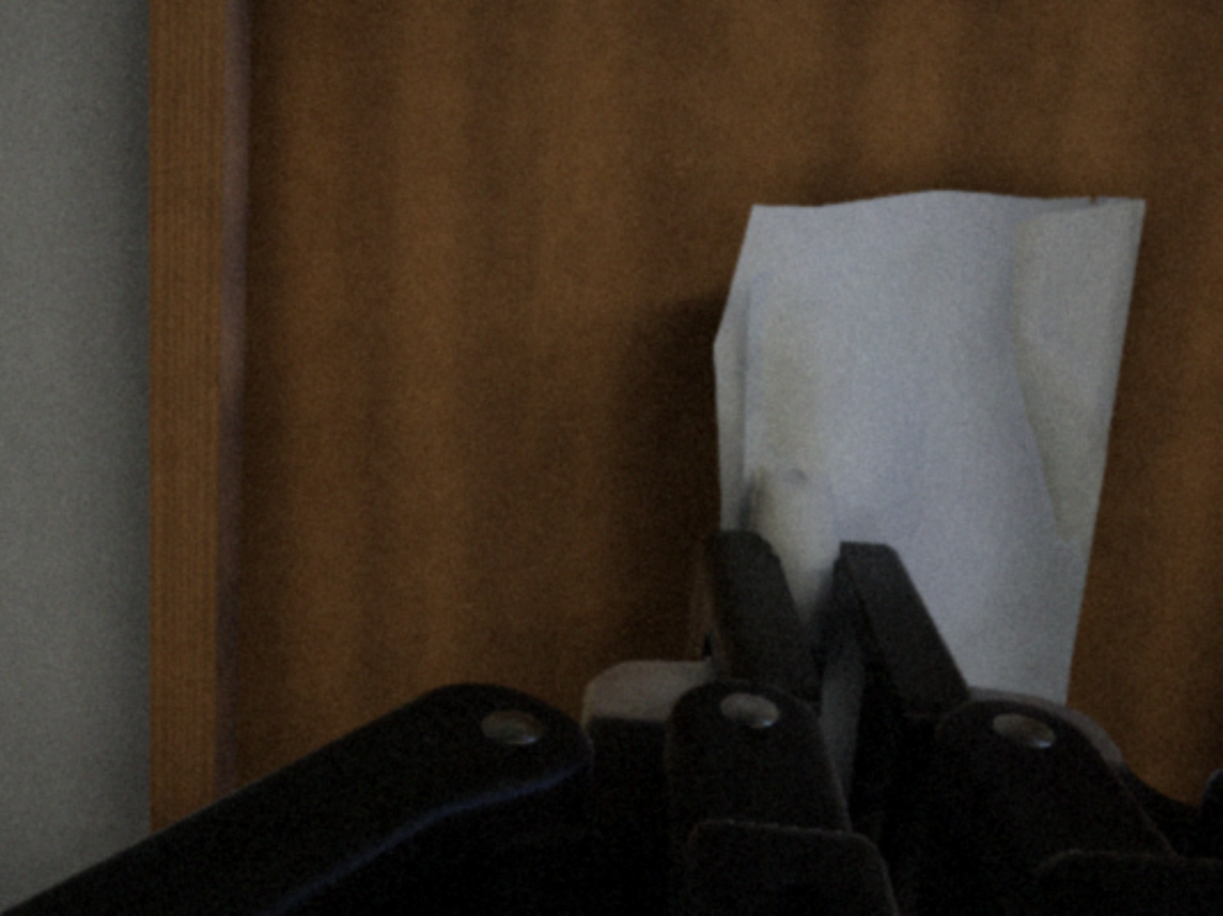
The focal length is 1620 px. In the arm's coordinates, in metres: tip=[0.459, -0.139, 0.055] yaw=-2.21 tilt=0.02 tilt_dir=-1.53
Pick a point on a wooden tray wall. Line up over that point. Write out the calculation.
Wooden tray wall: pixel (207, 623)
Where the gripper would land: (735, 501)
Offset right in the image ≈ -0.064 m
Offset up in the image ≈ -0.015 m
Image right, in the arm's axes = (cos(yaw), sin(yaw)) = (cos(-2.21), sin(-2.21)) = (-0.597, -0.803)
Image up, in the arm's axes = (-sin(yaw), cos(yaw)) = (0.803, -0.597)
Move = offset right × image right + offset up × image up = -0.064 × (-0.597, -0.803) + (-0.015) × (0.803, -0.597) = (0.026, 0.060) m
Goal = tip + move = (0.459, -0.139) + (0.026, 0.060) = (0.485, -0.079) m
Distance to move = √(0.026² + 0.060²) = 0.065 m
Lined up before the move (within 0.02 m)? 0.065 ≥ 0.02, so no
